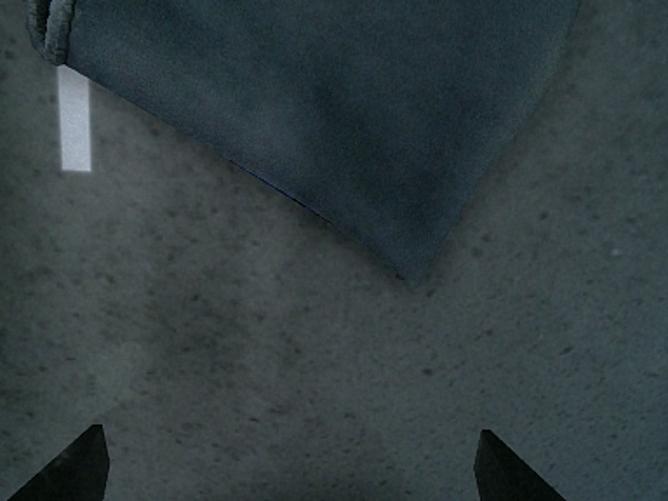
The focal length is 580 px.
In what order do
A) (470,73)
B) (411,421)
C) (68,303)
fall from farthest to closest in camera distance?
(411,421), (68,303), (470,73)

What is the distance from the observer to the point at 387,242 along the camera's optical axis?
0.193m

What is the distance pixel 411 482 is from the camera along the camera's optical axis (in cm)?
25.5

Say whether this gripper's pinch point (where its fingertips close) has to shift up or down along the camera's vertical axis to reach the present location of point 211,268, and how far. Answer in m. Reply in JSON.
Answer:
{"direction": "up", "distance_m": 0.029}

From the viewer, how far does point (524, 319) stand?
0.229 m

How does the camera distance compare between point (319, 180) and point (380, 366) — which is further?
point (380, 366)

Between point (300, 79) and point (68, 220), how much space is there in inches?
3.45

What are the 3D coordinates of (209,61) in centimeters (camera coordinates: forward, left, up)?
(15.7, 3.4, 5.2)

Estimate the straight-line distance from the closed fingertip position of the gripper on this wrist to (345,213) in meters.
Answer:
0.098

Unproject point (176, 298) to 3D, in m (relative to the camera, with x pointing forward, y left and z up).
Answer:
(0.199, 0.055, -0.017)

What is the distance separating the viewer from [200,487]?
0.236m

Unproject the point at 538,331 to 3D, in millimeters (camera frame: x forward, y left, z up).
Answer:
(233, -80, -32)

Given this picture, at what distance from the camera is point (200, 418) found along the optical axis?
22.2cm

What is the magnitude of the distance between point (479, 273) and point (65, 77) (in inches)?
6.08

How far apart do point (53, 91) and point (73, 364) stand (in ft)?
0.318

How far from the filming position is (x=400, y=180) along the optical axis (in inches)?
7.16

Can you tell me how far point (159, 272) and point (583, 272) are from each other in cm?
15.7

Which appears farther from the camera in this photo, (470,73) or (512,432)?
(512,432)

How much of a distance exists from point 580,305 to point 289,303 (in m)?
0.114

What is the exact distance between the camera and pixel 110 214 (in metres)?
0.183

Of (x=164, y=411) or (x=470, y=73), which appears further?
(x=164, y=411)

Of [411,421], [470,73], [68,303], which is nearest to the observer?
[470,73]

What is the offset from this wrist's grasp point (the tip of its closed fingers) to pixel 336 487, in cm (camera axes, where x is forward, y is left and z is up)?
(14.8, -0.9, -6.7)

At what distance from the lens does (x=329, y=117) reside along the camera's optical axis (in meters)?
0.168

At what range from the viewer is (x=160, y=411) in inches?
8.55

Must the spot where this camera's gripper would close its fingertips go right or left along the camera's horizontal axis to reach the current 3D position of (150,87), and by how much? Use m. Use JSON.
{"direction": "left", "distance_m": 0.044}

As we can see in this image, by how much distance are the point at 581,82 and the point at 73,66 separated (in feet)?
0.519
